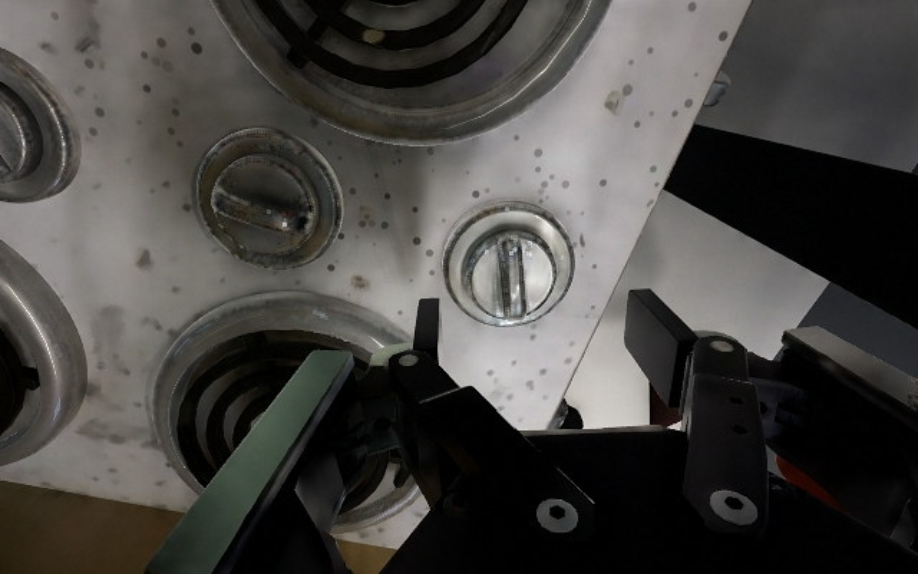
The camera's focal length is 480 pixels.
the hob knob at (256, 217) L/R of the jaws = left
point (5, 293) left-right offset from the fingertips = left by 0.198m
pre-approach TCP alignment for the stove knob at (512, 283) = left by 0.005m and up by 0.004m
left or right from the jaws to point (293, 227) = left
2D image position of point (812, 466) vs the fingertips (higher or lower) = lower
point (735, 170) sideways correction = right by 0.228m
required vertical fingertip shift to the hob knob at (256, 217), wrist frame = up by 0.030m
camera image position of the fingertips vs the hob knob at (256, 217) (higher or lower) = lower
